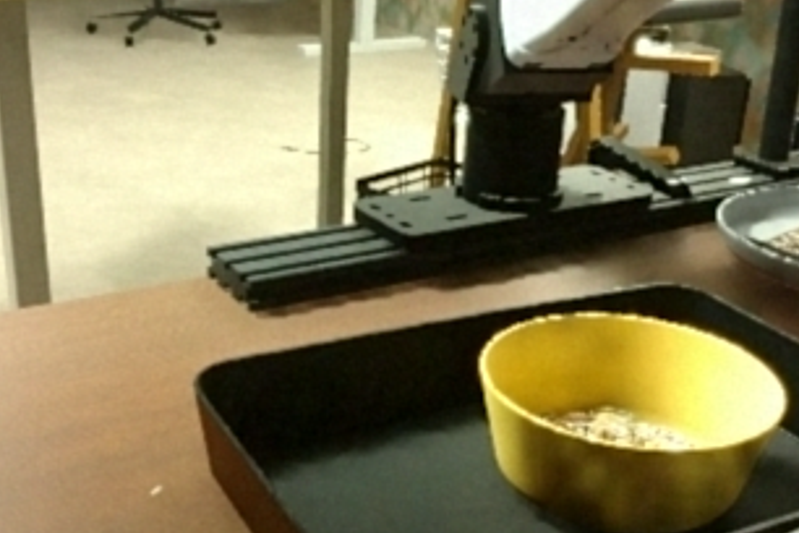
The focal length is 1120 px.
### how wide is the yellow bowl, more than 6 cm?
yes

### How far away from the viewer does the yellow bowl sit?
40.9 cm

